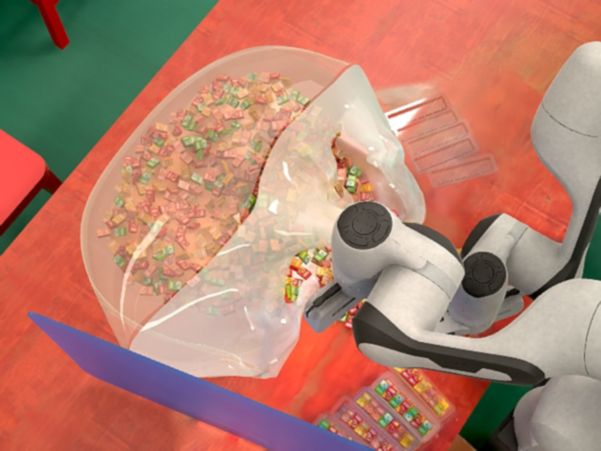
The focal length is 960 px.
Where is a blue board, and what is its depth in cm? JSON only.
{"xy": [205, 402], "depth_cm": 154.3}
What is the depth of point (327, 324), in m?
1.41
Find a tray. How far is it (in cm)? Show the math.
Pixel: (404, 393)
Edge pixels: (374, 380), (433, 434)
Size in the image = sqrt((433 - 374)^2 + (434 - 380)^2) = 80 px
True size ≈ 13.8 cm
Distance = focal length * true size / size in the image = 960 * 13.8 / 80 = 165.6 cm
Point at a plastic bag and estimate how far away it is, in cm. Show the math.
Pixel: (218, 152)
Edge pixels: (119, 342), (368, 82)
Size in the image = sqrt((368 - 119)^2 + (342 - 82)^2) = 360 px
True size ≈ 70.3 cm
Distance = focal length * true size / size in the image = 960 * 70.3 / 360 = 187.5 cm
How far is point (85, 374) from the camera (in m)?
1.79
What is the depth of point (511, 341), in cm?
111.2
